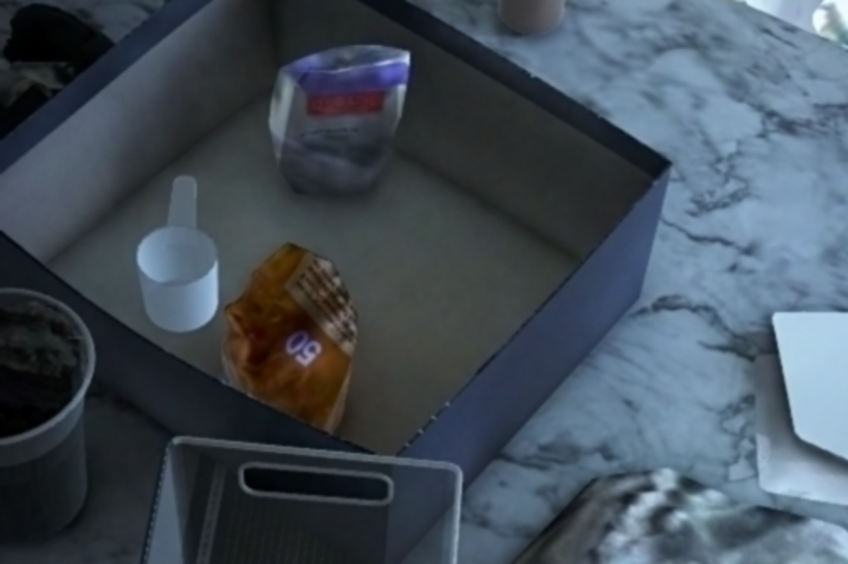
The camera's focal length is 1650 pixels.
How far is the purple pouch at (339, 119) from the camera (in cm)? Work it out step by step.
True size ≈ 7.9 cm
Edge pixels: (270, 111), (396, 127)
Size in the image = √((396 - 270)² + (127 - 111)²) = 127 px
Depth = focal length × true size / size in the image = 1650 × 7.9 / 127 = 102.6 cm
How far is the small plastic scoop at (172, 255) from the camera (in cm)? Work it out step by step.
True size ≈ 4.8 cm
Edge pixels: (136, 262), (216, 247)
Size in the image = √((216 - 136)² + (262 - 247)²) = 81 px
Depth = focal length × true size / size in the image = 1650 × 4.8 / 81 = 97.8 cm
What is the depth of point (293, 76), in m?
0.998
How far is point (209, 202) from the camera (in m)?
1.069
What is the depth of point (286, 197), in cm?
107.9
